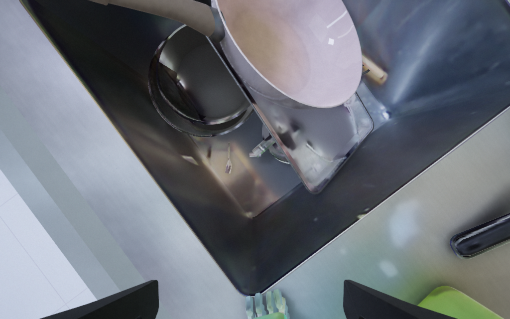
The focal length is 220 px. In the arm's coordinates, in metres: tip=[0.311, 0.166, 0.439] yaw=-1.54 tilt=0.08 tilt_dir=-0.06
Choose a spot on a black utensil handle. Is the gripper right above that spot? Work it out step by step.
Black utensil handle: at (489, 231)
Spot straight below the gripper: (253, 184)
Gap right in the picture: about 0.255 m
Gap up in the picture: about -0.017 m
Picture right, in the arm's axes = (cos(yaw), sin(yaw)) = (cos(-1.54), sin(-1.54)) = (0.031, -1.000)
Picture up, in the arm's axes = (-sin(yaw), cos(yaw)) = (1.000, 0.031)
Move = gap right * picture right + gap up * picture up = 0.255 * (0.031, -1.000) + (-0.017) * (1.000, 0.031) = (-0.009, -0.256) m
Goal = tip + move = (0.311, 0.166) + (-0.009, -0.256) = (0.302, -0.090) m
Distance to move = sqrt((-0.009)^2 + (-0.256)^2) = 0.256 m
Lined up (within 0.02 m)? 0.256 >= 0.02, so no
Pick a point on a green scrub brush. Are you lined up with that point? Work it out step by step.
Green scrub brush: at (281, 308)
Spot straight below the gripper: (253, 184)
Gap right in the picture: about 0.030 m
Gap up in the picture: about -0.094 m
Picture right, in the arm's axes = (cos(yaw), sin(yaw)) = (cos(-1.54), sin(-1.54)) = (0.031, -1.000)
Picture up, in the arm's axes = (-sin(yaw), cos(yaw)) = (1.000, 0.031)
Move = gap right * picture right + gap up * picture up = 0.030 * (0.031, -1.000) + (-0.094) * (1.000, 0.031) = (-0.093, -0.033) m
Goal = tip + move = (0.311, 0.166) + (-0.093, -0.033) = (0.218, 0.133) m
Distance to move = sqrt((-0.093)^2 + (-0.033)^2) = 0.099 m
Lined up (within 0.02 m)? 0.099 >= 0.02, so no
